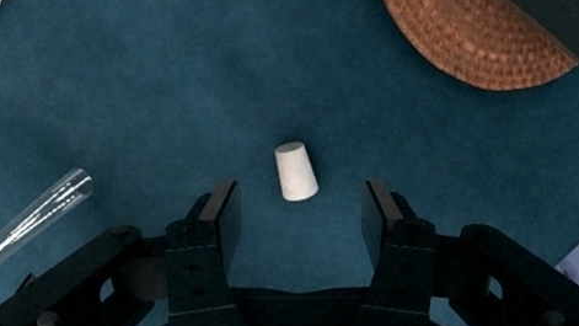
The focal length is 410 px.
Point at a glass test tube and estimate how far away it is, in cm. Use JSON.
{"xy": [37, 212], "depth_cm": 22.3}
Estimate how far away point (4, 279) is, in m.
0.276
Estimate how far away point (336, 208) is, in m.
0.243
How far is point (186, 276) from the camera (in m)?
0.077
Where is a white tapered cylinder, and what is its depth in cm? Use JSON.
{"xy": [295, 155], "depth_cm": 21.2}
